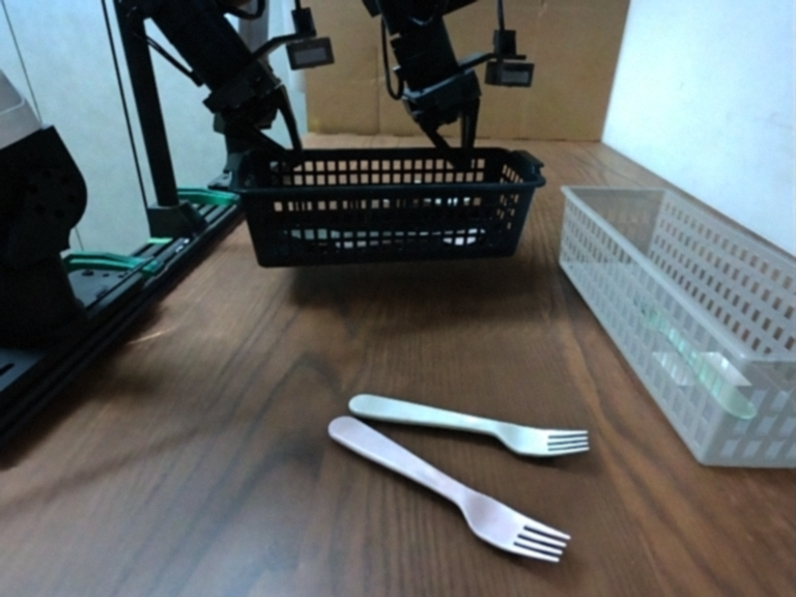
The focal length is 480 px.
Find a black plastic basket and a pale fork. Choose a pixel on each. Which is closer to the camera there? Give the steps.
Black plastic basket: at (263, 229), depth ≈ 43.8 cm
Pale fork: at (360, 403), depth ≈ 34.0 cm
Compare the depths: 34.0 < 43.8
Closer to the camera: pale fork
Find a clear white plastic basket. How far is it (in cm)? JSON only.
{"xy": [670, 384], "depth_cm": 33.3}
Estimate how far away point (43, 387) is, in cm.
34.2
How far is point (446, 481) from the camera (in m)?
0.277
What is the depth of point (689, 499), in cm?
28.3
